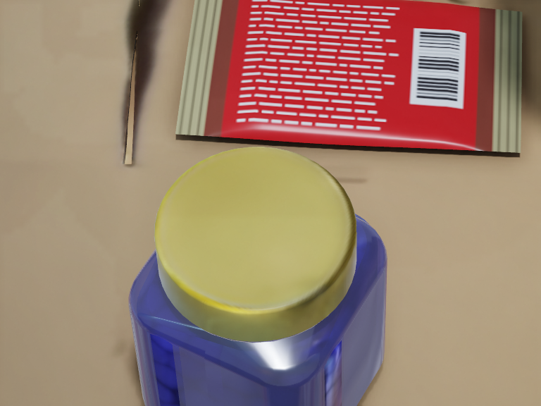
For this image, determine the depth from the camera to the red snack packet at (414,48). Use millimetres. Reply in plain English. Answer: The estimated depth of the red snack packet at (414,48) from the camera is 734 millimeters.
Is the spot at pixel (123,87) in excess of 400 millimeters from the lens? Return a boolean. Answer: true
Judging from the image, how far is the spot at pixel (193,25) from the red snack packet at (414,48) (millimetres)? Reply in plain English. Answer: The real-world distance between the spot at pixel (193,25) and the red snack packet at (414,48) is approximately 78 millimeters.
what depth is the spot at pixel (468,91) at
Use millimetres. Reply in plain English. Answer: The spot at pixel (468,91) sits 726 millimeters from the camera.
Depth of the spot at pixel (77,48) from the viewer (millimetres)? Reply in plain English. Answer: Along the camera's viewing axis, the spot at pixel (77,48) is 744 millimeters out.
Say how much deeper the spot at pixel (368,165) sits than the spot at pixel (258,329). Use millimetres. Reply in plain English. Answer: Subtracting the depth of the spot at pixel (258,329) from that of the spot at pixel (368,165) gives 130 millimeters.
